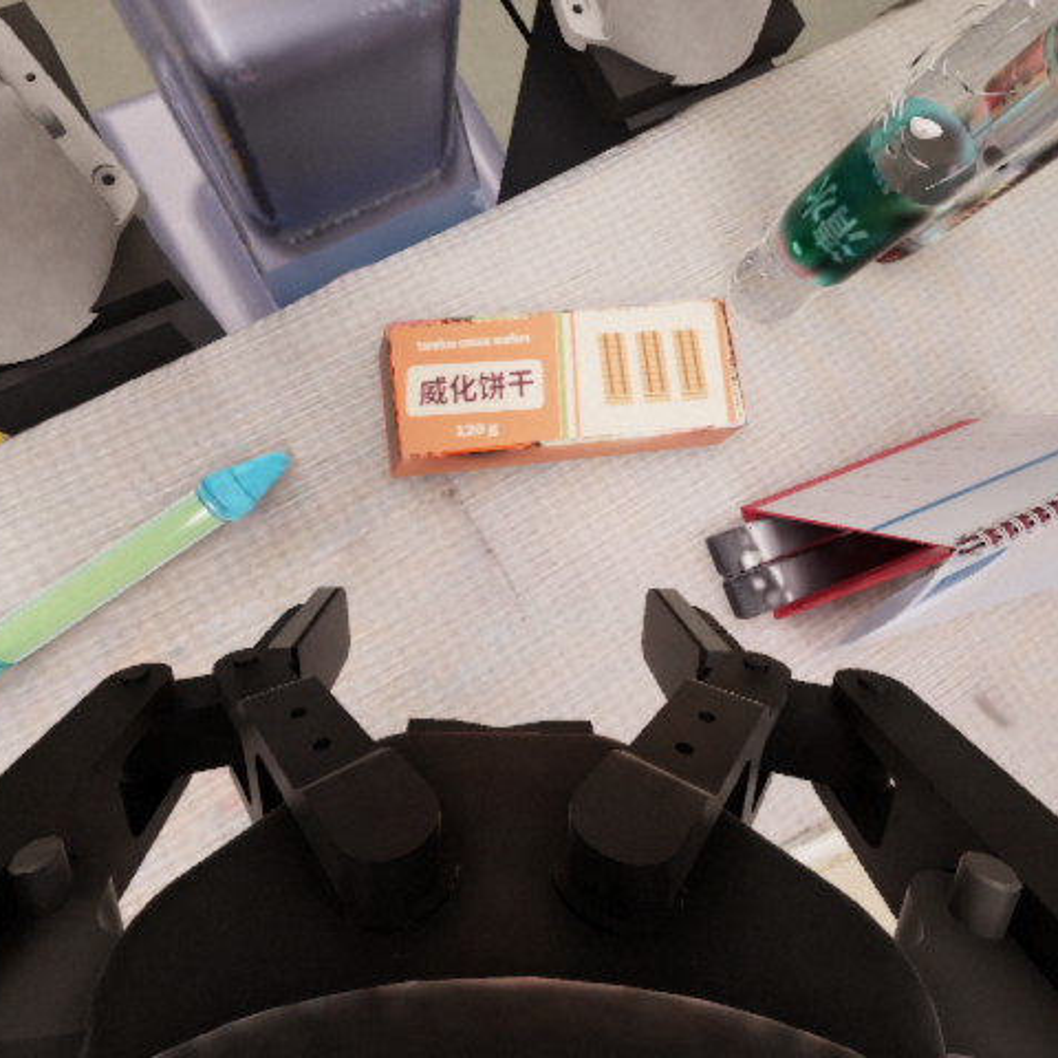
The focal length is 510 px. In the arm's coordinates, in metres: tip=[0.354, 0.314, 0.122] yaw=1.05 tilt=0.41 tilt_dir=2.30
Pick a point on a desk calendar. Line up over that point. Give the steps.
Desk calendar: pixel (1017, 494)
Going straight down, the gripper lands at: (455, 594)
Gap right in the image ≈ 0.268 m
Gap up in the image ≈ 0.053 m
Image right, in the arm's axes = (cos(yaw), sin(yaw)) = (cos(1.05), sin(1.05)) = (0.498, 0.867)
Image up, in the arm's axes = (-sin(yaw), cos(yaw)) = (-0.867, 0.498)
Move = gap right × image right + gap up × image up = 0.268 × (0.498, 0.867) + 0.053 × (-0.867, 0.498) = (0.088, 0.259) m
Goal = tip + move = (0.354, 0.314) + (0.088, 0.259) = (0.442, 0.573) m
Distance to move = √(0.088² + 0.259²) = 0.274 m
Lined up already (within 0.02 m)? 0.274 ≥ 0.02, so no
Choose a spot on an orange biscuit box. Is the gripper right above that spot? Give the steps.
Orange biscuit box: pixel (490, 419)
Going straight down, the gripper lands at: (455, 594)
Gap right in the image ≈ 0.018 m
Gap up in the image ≈ 0.106 m
Image right, in the arm's axes = (cos(yaw), sin(yaw)) = (cos(1.05), sin(1.05)) = (0.498, 0.867)
Image up, in the arm's axes = (-sin(yaw), cos(yaw)) = (-0.867, 0.498)
Move = gap right × image right + gap up × image up = 0.018 × (0.498, 0.867) + 0.106 × (-0.867, 0.498) = (-0.083, 0.068) m
Goal = tip + move = (0.354, 0.314) + (-0.083, 0.068) = (0.271, 0.382) m
Distance to move = √((-0.083)² + 0.068²) = 0.107 m
Lined up (within 0.02 m)? 0.107 ≥ 0.02, so no
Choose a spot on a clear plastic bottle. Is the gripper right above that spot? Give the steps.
Clear plastic bottle: pixel (827, 228)
Going straight down, the gripper lands at: (455, 594)
Gap right in the image ≈ 0.195 m
Gap up in the image ≈ 0.201 m
Image right, in the arm's axes = (cos(yaw), sin(yaw)) = (cos(1.05), sin(1.05)) = (0.498, 0.867)
Image up, in the arm's axes = (-sin(yaw), cos(yaw)) = (-0.867, 0.498)
Move = gap right × image right + gap up × image up = 0.195 × (0.498, 0.867) + 0.201 × (-0.867, 0.498) = (-0.077, 0.269) m
Goal = tip + move = (0.354, 0.314) + (-0.077, 0.269) = (0.277, 0.583) m
Distance to move = √((-0.077)² + 0.269²) = 0.280 m
Lined up (within 0.02 m)? 0.280 ≥ 0.02, so no
